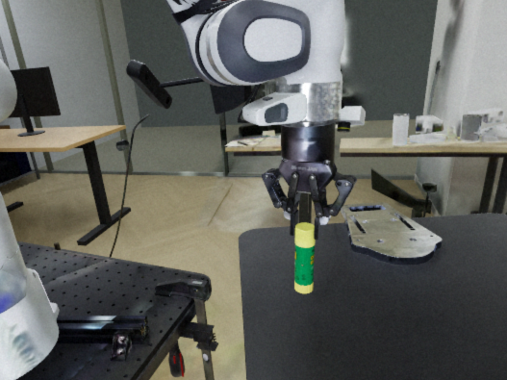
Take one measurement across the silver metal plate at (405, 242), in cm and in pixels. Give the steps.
Real span ≈ 21.4 cm
Edges: (344, 218), (436, 249)
Span in the image = sqrt((436 - 344)^2 + (249 - 218)^2) = 97 px
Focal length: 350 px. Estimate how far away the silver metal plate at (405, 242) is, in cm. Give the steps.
Distance from the camera = focal length * real span / span in the image = 350 * 21.4 / 97 = 77.2 cm
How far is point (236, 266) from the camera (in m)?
2.112
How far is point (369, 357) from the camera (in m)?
0.514
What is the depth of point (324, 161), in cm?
49.1
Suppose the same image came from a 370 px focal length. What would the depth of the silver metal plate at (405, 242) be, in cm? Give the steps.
Distance from the camera = focal length * real span / span in the image = 370 * 21.4 / 97 = 81.6 cm
